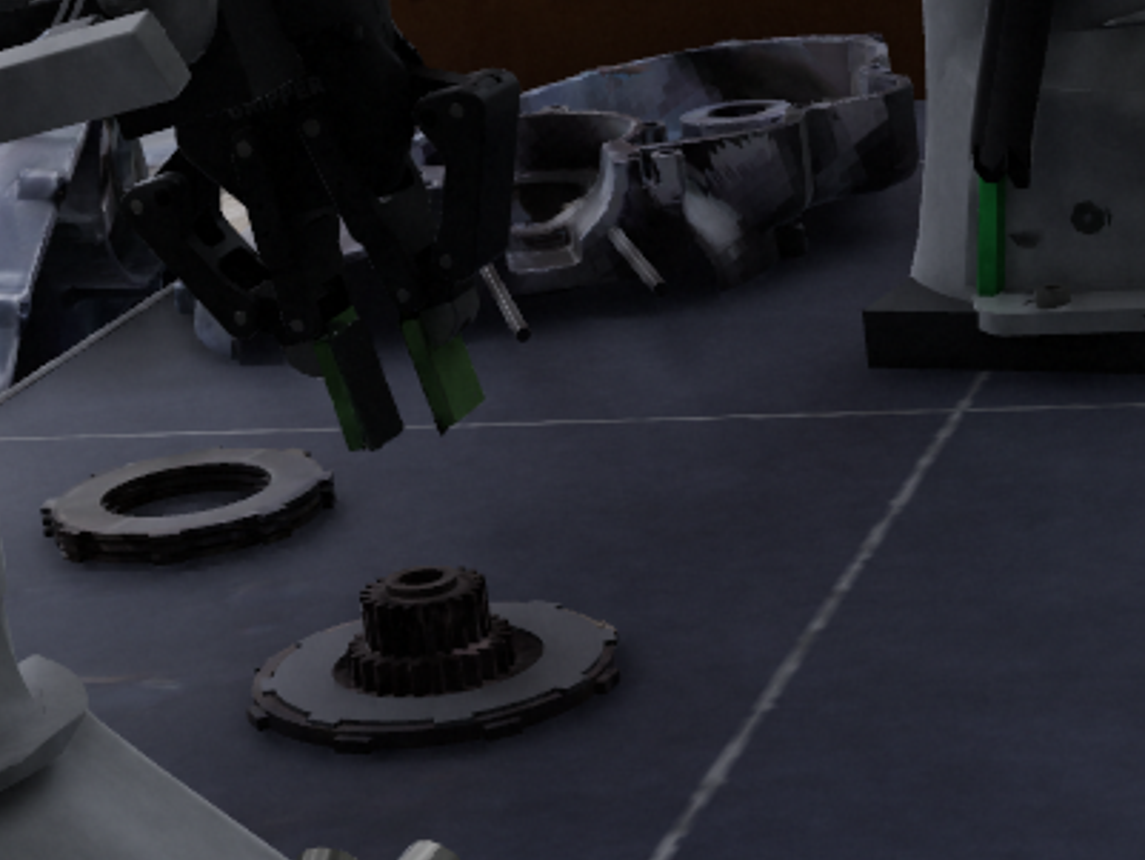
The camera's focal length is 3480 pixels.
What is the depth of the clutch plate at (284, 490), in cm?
124.8
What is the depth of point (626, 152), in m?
1.463
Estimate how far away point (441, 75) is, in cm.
102.6
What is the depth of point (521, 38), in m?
1.892
